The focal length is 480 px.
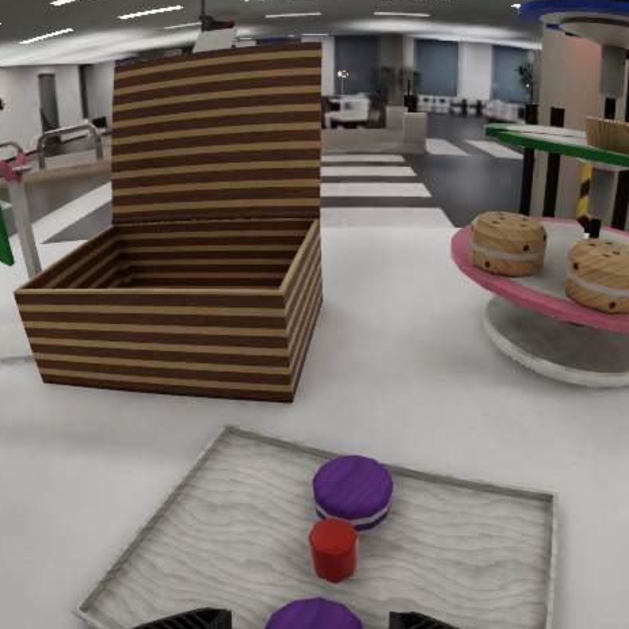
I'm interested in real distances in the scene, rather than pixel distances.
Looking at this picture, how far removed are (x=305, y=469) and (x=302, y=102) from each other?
28.8 centimetres

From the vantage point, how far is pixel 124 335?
0.294 metres

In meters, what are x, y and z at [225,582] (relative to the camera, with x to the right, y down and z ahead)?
(-0.039, 0.113, 0.181)

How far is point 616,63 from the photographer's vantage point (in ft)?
0.822

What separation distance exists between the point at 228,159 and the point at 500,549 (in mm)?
351

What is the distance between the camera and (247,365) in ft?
0.950

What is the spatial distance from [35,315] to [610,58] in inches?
16.93

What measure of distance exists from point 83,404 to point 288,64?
30.9 centimetres

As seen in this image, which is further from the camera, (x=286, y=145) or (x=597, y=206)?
(x=286, y=145)

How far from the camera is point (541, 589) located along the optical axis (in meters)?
0.164

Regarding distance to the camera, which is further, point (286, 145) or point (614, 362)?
point (286, 145)

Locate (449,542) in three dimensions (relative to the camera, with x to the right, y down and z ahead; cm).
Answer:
(5.9, 10.2, 19.3)

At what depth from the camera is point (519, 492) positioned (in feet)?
0.689

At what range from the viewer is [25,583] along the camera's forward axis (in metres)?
0.176

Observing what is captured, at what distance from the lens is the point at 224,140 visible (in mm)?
390

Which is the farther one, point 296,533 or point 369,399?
point 369,399

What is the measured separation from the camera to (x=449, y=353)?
13.48 inches

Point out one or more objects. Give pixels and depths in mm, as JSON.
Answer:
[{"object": "round pastry", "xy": [621, 289], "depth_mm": 231}, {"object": "striped box", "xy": [220, 204], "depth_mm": 403}]
